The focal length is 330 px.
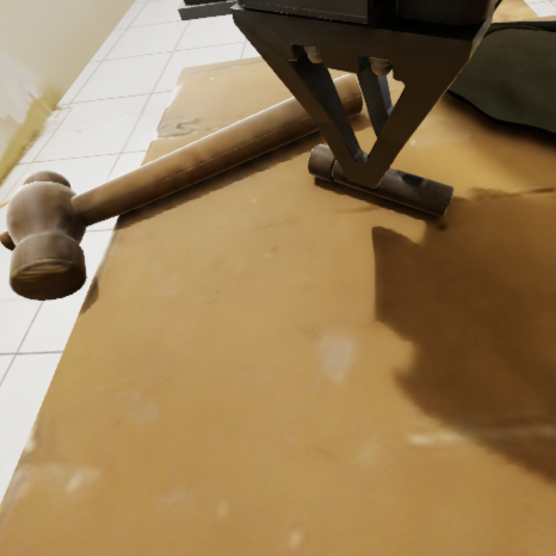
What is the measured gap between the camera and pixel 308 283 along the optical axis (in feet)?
0.491

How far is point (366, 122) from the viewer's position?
0.645 feet

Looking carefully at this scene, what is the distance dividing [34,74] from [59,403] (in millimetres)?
1453

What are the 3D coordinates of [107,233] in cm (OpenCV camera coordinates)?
(-39.5, -11.9, 84.8)

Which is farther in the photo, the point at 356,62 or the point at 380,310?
the point at 380,310

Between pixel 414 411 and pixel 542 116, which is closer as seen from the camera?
pixel 414 411

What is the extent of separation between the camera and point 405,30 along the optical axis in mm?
66

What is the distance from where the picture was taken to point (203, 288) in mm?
162

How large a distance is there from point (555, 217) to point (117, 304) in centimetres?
21.0

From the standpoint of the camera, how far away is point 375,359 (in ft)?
0.417

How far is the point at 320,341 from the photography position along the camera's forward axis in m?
0.136

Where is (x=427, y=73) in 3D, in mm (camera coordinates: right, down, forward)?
(38, -51, 72)

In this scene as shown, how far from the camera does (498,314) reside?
0.123 m

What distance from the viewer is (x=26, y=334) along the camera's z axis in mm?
747

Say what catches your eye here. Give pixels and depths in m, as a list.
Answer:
- rusty ball peen hammer (53, 260): 0.160 m

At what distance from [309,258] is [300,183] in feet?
0.170

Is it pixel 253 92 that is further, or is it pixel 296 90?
pixel 253 92

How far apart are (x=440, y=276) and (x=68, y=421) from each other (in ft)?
0.524
